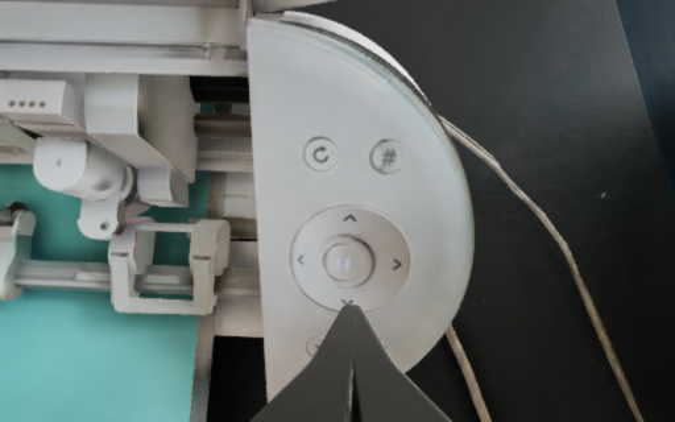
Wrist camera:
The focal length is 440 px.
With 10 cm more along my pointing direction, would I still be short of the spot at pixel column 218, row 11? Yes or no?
No

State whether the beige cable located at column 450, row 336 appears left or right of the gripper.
right

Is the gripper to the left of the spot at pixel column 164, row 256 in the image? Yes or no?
No

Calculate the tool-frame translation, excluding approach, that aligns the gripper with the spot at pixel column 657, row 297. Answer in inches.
right: 6.1, then down: 2.4

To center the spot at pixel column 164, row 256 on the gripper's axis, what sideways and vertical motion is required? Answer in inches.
left: 3.2, then down: 1.1

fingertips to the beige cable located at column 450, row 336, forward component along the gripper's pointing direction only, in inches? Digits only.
2.8

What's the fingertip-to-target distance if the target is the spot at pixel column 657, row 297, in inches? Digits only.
7.5

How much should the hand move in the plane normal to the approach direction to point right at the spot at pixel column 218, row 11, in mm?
left: 41, then up: 72

